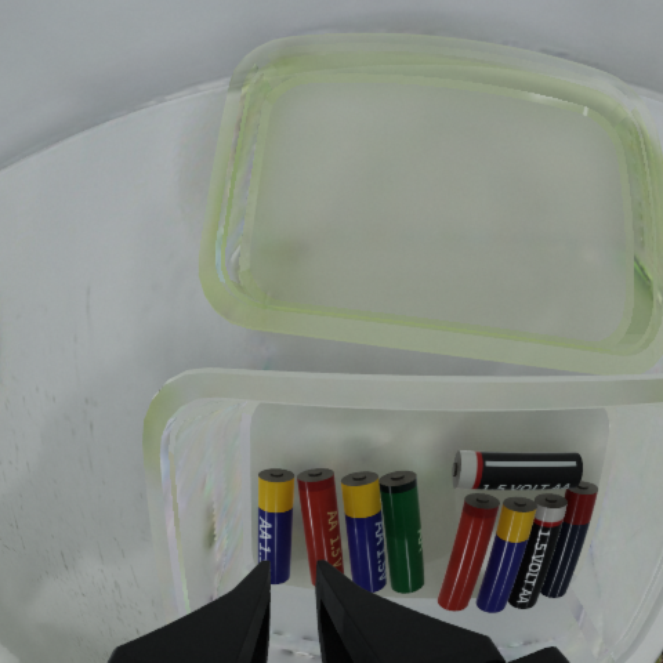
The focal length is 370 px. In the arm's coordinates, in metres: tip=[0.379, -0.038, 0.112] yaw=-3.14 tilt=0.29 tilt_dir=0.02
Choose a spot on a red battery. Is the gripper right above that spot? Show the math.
Red battery: pixel (318, 484)
Going straight down, the gripper lands at: (306, 545)
Offset right in the image ≈ 0.004 m
Offset up in the image ≈ 0.028 m
Image right, in the arm's axes = (cos(yaw), sin(yaw)) = (cos(-3.14), sin(-3.14)) = (-1.000, -0.002)
Image up, in the arm's axes = (-sin(yaw), cos(yaw)) = (0.002, -1.000)
Move = offset right * image right + offset up * image up = 0.004 * (-1.000, -0.002) + 0.028 * (0.002, -1.000) = (-0.004, -0.028) m
Target = tip + move = (0.379, -0.038) + (-0.004, -0.028) = (0.375, -0.066) m
Distance to move = sqrt((-0.004)^2 + (-0.028)^2) = 0.028 m
Lined up (within 0.02 m)? 0.028 >= 0.02, so no
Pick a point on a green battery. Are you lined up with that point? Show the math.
Green battery: pixel (404, 506)
Going straight down, the gripper lands at: (306, 545)
Offset right in the image ≈ 0.034 m
Offset up in the image ≈ 0.022 m
Image right, in the arm's axes = (cos(yaw), sin(yaw)) = (cos(-3.14), sin(-3.14)) = (-1.000, -0.002)
Image up, in the arm's axes = (-sin(yaw), cos(yaw)) = (0.002, -1.000)
Move = offset right * image right + offset up * image up = 0.034 * (-1.000, -0.002) + 0.022 * (0.002, -1.000) = (-0.034, -0.022) m
Target = tip + move = (0.379, -0.038) + (-0.034, -0.022) = (0.345, -0.060) m
Distance to move = sqrt((-0.034)^2 + (-0.022)^2) = 0.040 m
Lined up (within 0.02 m)? 0.040 >= 0.02, so no
